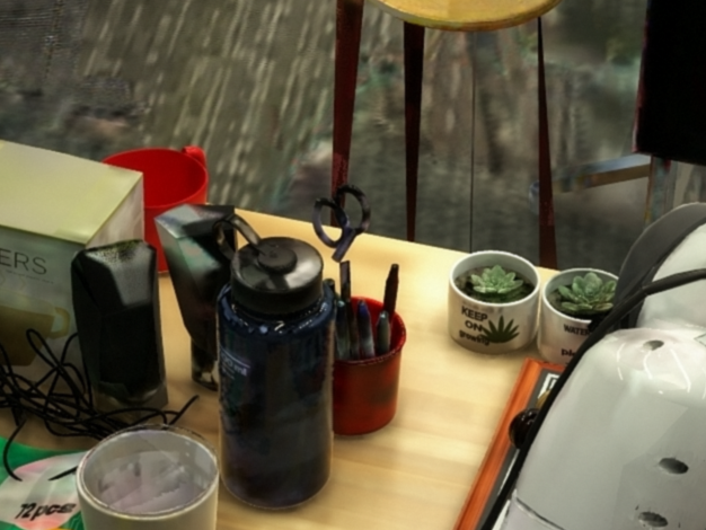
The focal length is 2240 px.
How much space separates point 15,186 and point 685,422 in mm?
861

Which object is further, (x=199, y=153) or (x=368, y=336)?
(x=199, y=153)

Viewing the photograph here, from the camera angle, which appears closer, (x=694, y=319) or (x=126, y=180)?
(x=694, y=319)

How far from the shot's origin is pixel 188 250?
179.6 cm

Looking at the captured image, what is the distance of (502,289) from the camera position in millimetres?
1924

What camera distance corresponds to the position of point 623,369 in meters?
1.135

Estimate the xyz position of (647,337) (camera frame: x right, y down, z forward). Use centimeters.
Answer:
(15.2, 3.7, 115.2)

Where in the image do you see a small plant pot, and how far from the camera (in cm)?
(500,297), 192.9 cm

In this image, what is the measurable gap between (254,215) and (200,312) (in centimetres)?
27.9

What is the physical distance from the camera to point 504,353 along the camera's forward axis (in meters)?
1.929

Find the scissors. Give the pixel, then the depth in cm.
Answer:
(343, 244), 184.8 cm

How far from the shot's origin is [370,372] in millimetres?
1800

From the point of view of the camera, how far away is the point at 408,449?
6.000 ft

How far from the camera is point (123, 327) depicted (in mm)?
1753

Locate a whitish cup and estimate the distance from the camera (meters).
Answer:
(141, 480), 1.672 meters

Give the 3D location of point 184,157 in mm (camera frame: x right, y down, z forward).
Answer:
(-153, -98, 2036)

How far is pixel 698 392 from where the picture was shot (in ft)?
3.702

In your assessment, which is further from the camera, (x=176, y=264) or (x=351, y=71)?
(x=351, y=71)

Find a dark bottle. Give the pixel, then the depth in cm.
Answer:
[271,385], 169.0 cm

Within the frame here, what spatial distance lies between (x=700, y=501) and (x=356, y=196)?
0.746 metres
